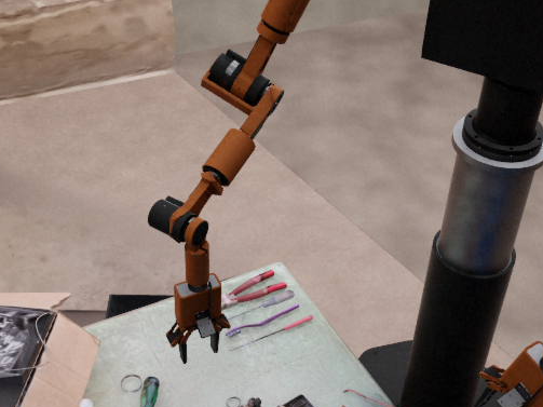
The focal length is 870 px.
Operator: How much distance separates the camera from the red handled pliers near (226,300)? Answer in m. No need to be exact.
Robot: 1.9
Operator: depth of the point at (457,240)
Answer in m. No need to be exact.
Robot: 1.6
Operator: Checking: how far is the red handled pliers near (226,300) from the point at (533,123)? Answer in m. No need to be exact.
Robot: 0.8
